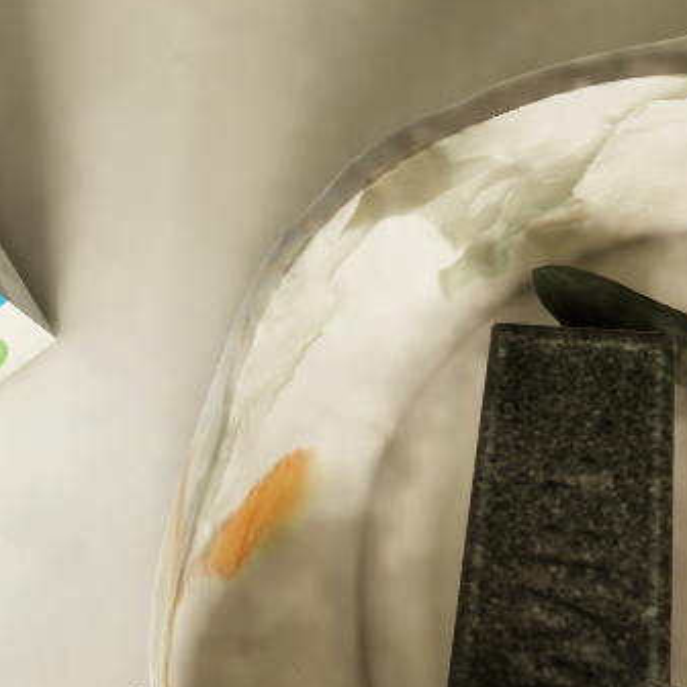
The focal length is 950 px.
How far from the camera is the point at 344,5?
1.297 feet

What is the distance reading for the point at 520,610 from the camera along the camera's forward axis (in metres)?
0.23

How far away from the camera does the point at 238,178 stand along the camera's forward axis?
1.223ft

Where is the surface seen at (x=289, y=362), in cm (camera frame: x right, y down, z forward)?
(-1.6, 0.4, 26.6)

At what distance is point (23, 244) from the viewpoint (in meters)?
0.39

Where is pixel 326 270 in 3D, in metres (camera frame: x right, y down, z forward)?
(-0.005, -0.021, 0.260)

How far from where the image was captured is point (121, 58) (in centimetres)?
41.9

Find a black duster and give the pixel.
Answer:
[608, 491]

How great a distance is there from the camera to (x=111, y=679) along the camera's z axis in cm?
30.7

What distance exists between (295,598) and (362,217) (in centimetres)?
10.9

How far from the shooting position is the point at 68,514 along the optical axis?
1.096ft

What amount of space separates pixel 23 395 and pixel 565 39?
9.70 inches

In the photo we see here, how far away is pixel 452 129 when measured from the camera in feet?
0.85
